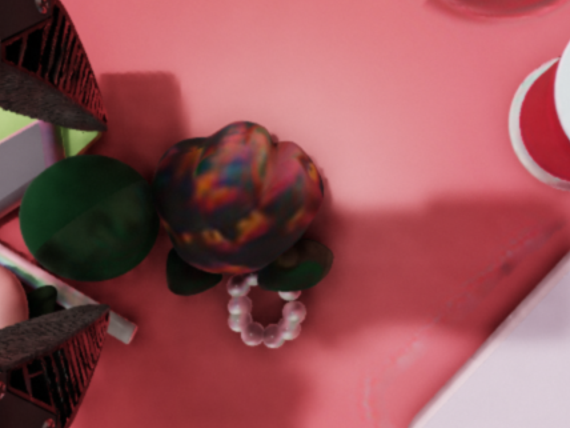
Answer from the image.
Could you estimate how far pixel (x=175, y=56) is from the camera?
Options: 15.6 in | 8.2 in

8.2 in

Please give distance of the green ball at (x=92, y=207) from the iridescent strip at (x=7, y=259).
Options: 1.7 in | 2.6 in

2.6 in

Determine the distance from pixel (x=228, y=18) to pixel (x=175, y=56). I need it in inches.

1.0 in

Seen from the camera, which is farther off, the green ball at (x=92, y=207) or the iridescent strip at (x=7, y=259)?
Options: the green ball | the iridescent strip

the iridescent strip

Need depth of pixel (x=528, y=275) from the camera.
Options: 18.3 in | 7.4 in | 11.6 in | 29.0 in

7.4 in

